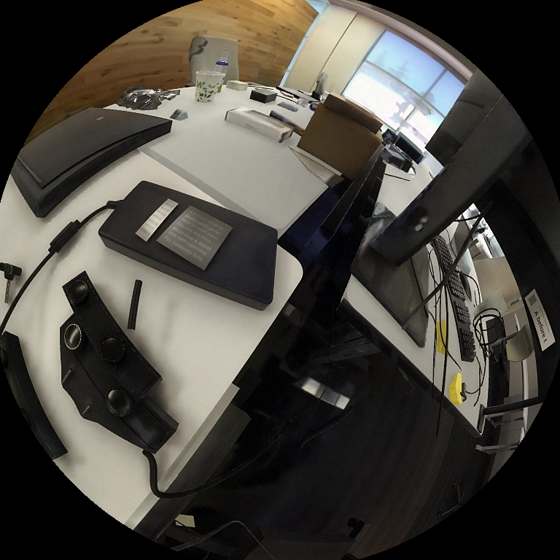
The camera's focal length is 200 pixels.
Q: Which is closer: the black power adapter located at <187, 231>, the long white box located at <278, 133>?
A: The black power adapter.
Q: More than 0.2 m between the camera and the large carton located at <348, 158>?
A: Yes.
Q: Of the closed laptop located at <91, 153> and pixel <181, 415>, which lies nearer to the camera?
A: Pixel <181, 415>.
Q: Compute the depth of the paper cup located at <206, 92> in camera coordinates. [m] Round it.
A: 0.38 m.
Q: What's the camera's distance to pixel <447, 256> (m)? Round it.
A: 0.46 m.
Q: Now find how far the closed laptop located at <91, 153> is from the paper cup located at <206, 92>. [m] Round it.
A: 0.42 m.
